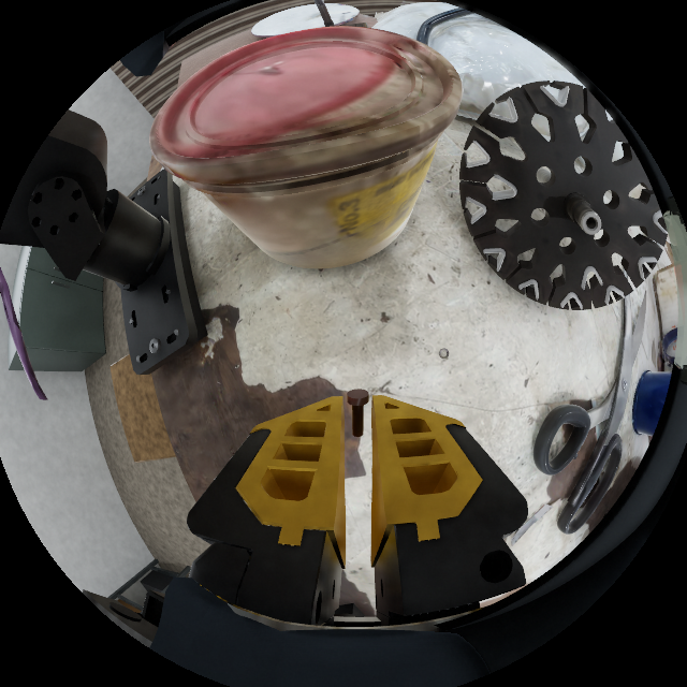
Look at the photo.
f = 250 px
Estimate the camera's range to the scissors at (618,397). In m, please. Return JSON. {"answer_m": 0.129}
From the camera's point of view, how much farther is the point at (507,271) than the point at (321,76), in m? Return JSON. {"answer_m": 0.076}
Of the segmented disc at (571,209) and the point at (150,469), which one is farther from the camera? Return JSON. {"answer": "point at (150,469)"}
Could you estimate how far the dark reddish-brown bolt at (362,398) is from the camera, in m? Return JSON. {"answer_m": 0.087}
